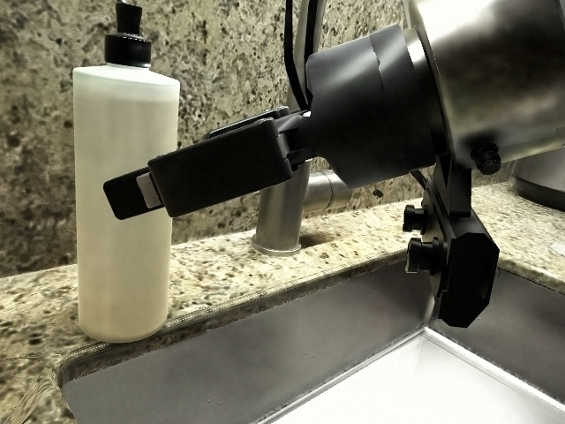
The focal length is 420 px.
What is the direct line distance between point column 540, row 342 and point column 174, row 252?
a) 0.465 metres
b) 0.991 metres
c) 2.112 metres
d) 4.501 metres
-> a
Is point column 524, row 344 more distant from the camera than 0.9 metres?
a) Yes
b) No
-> b
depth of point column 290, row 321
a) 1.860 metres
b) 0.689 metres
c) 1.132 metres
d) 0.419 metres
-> d
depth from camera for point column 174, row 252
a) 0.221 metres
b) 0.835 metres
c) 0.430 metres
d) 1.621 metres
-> c
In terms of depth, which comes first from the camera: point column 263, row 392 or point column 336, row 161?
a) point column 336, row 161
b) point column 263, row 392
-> a
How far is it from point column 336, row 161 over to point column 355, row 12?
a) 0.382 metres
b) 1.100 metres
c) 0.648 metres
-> a
